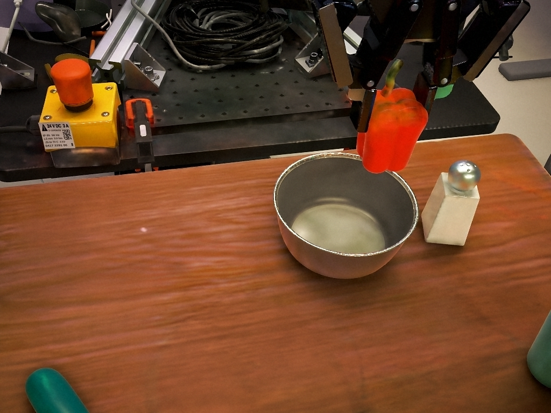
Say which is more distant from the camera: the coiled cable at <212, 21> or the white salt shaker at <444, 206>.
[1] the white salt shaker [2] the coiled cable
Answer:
[2] the coiled cable
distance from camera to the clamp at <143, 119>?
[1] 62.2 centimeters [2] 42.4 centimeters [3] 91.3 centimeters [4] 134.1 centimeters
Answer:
[1] 62.2 centimeters
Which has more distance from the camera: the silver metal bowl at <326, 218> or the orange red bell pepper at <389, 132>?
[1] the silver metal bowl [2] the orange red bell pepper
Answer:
[1] the silver metal bowl
